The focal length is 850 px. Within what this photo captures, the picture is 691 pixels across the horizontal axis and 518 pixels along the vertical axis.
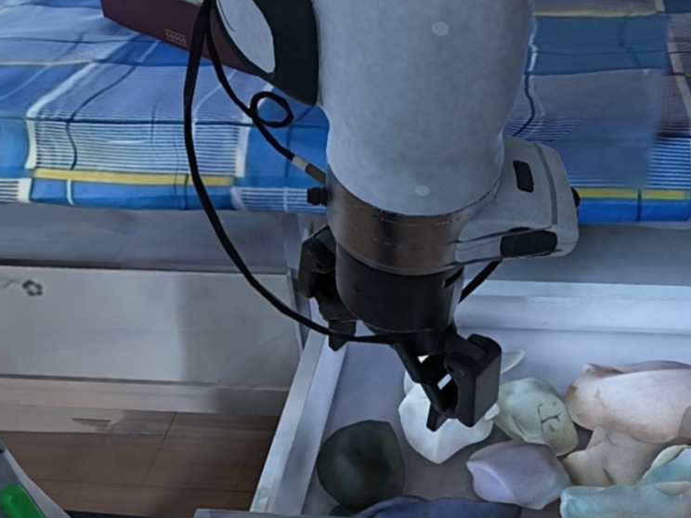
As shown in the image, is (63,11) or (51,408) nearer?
(63,11)

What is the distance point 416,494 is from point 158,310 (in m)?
0.307

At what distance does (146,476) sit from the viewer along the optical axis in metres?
0.944

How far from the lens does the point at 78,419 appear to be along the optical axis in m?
1.026

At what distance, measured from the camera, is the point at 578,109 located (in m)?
0.668

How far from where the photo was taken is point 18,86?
788 millimetres

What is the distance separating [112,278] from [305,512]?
0.289 meters

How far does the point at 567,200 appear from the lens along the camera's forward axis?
0.437m

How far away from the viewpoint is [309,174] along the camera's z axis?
20.02 inches

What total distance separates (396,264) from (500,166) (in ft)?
0.231

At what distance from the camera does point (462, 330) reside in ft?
2.825

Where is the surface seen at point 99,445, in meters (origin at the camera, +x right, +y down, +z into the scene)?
(-0.270, 0.206, 0.989)

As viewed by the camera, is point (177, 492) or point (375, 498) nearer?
point (375, 498)

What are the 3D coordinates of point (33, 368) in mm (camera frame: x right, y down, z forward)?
(-315, 111, 914)

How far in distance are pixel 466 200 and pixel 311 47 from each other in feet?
0.324

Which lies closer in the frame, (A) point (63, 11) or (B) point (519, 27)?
(B) point (519, 27)

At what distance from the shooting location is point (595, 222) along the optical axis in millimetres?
625
